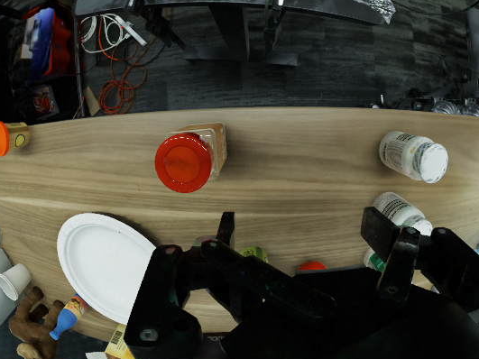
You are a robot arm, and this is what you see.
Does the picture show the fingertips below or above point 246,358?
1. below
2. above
2
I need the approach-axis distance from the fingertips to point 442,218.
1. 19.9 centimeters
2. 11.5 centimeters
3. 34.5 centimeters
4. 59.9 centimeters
2
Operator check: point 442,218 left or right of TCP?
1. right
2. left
1
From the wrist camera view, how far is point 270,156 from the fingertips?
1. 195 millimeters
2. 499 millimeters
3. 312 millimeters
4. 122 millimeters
4
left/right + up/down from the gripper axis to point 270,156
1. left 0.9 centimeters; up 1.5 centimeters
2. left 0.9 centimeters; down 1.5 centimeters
1
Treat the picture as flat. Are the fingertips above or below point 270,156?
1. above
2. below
2
